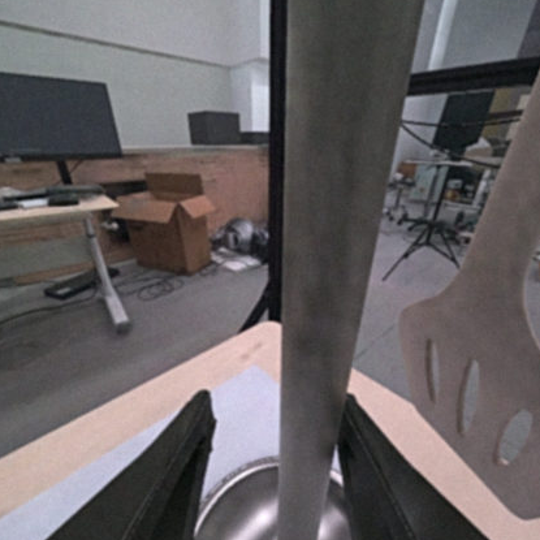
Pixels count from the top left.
Sideways move to line up with the spot at (435, 463), please. Answer in centimeters. Return JSON. Count right as positive.

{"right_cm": 14.7}

Sideways move to line up with the spot at (415, 384), please. Answer in centimeters. Return JSON. Positive means right.

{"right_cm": 7.9}

Sideways move to line up with the spot at (385, 405), please. Answer in centimeters. Return JSON. Use signs: + is right.

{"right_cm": 12.4}

